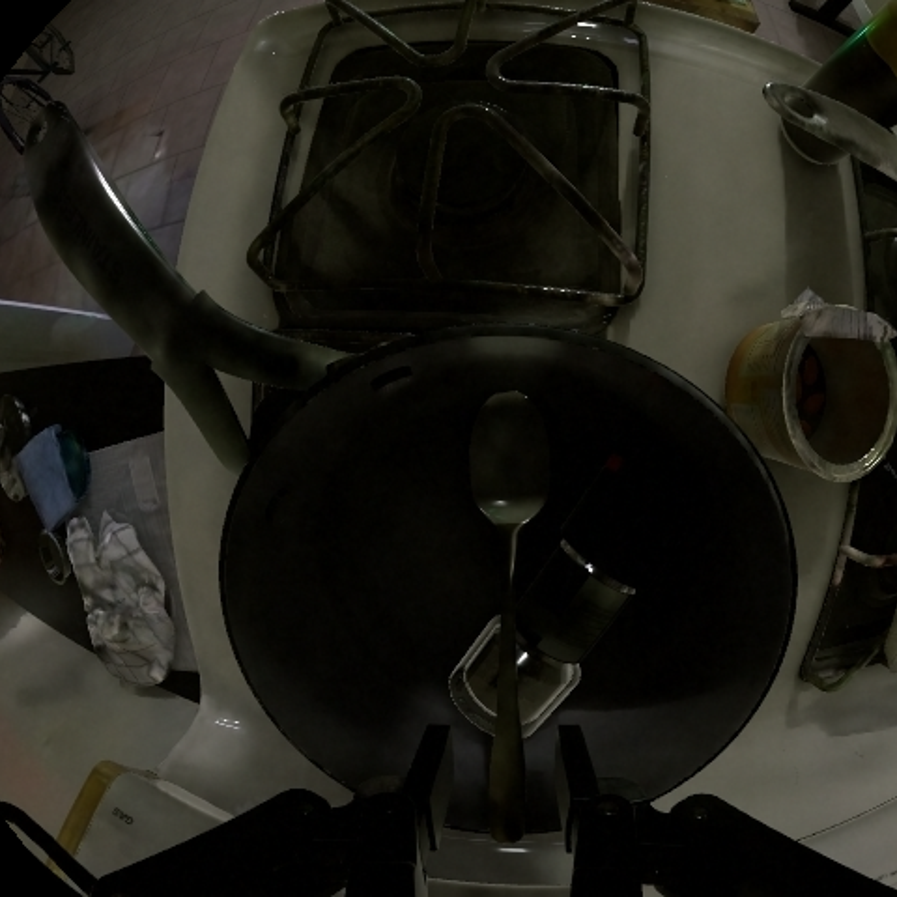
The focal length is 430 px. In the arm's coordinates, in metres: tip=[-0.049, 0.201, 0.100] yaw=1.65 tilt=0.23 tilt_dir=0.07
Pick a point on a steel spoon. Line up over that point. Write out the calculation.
Steel spoon: at (505, 455)
Going straight down, the gripper lands at: (503, 721)
Error right in the picture: about 0.000 m
Error up in the picture: about 0.083 m
Picture right, in the arm's axes = (cos(yaw), sin(yaw)) = (cos(1.65), sin(1.65)) = (-0.079, 0.997)
Picture up, in the arm's axes = (-sin(yaw), cos(yaw)) = (-0.997, -0.079)
Move = error right * picture right + error up * picture up = 0.000 * (-0.079, 0.997) + 0.083 * (-0.997, -0.079) = (-0.083, -0.007) m
Goal = tip + move = (-0.049, 0.201) + (-0.083, -0.007) = (-0.132, 0.194) m
Distance to move = sqrt((-0.083)^2 + (-0.007)^2) = 0.083 m
Lined up already (within 0.02 m)? 0.083 >= 0.02, so no
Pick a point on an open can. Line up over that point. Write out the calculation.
Open can: at (875, 408)
Going straight down, the gripper lands at: (503, 721)
Error right in the picture: about 0.202 m
Error up in the picture: about 0.106 m
Picture right, in the arm's axes = (cos(yaw), sin(yaw)) = (cos(1.65), sin(1.65)) = (-0.079, 0.997)
Picture up, in the arm's axes = (-sin(yaw), cos(yaw)) = (-0.997, -0.079)
Move = error right * picture right + error up * picture up = 0.202 * (-0.079, 0.997) + 0.106 * (-0.997, -0.079) = (-0.122, 0.193) m
Goal = tip + move = (-0.049, 0.201) + (-0.122, 0.193) = (-0.171, 0.394) m
Distance to move = sqrt((-0.122)^2 + 0.193^2) = 0.228 m
Lined up already (within 0.02 m)? 0.228 >= 0.02, so no
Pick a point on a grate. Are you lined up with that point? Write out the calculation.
Grate: at (288, 113)
Going straight down, the gripper lands at: (503, 721)
Error right in the picture: about -0.129 m
Error up in the picture: about 0.280 m
Picture right, in the arm's axes = (cos(yaw), sin(yaw)) = (cos(1.65), sin(1.65)) = (-0.079, 0.997)
Picture up, in the arm's axes = (-sin(yaw), cos(yaw)) = (-0.997, -0.079)
Move = error right * picture right + error up * picture up = -0.129 * (-0.079, 0.997) + 0.280 * (-0.997, -0.079) = (-0.269, -0.151) m
Goal = tip + move = (-0.049, 0.201) + (-0.269, -0.151) = (-0.318, 0.050) m
Distance to move = sqrt((-0.269)^2 + (-0.151)^2) = 0.308 m
Lined up (within 0.02 m)? 0.308 >= 0.02, so no
